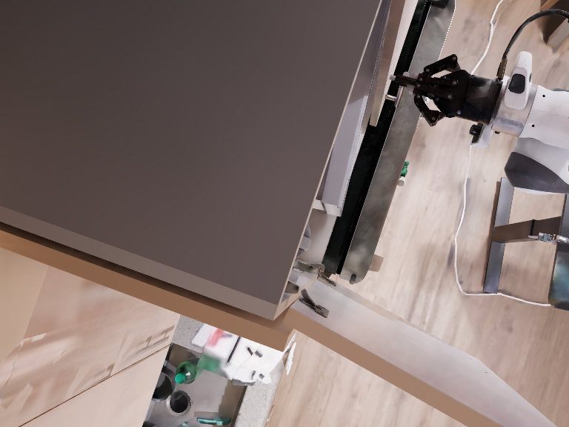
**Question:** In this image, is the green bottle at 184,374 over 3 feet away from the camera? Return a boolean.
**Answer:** true

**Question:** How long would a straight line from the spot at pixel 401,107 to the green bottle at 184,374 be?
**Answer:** 5 feet

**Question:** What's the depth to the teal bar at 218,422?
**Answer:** 7 feet

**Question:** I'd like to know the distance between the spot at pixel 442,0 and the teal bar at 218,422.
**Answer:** 6 feet

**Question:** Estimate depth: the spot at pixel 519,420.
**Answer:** 2 feet

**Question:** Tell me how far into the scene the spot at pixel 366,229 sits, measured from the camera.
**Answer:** 4 feet

